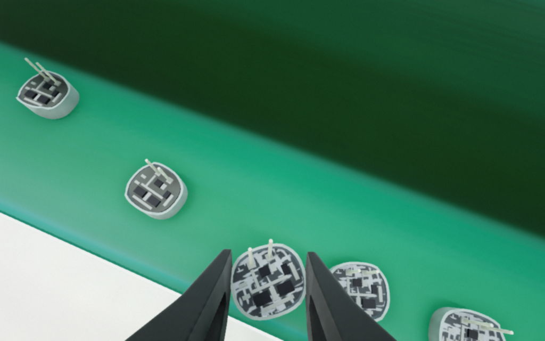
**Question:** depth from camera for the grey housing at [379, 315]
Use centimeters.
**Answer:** 12.5

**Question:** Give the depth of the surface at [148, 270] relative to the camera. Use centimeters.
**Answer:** 14.0

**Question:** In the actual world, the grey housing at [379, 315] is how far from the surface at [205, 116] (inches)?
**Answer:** 5.5

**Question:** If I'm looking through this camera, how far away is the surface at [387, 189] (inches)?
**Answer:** 6.3

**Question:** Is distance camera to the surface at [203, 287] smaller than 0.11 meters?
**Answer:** Yes.

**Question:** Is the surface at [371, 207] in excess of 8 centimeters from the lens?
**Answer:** Yes.

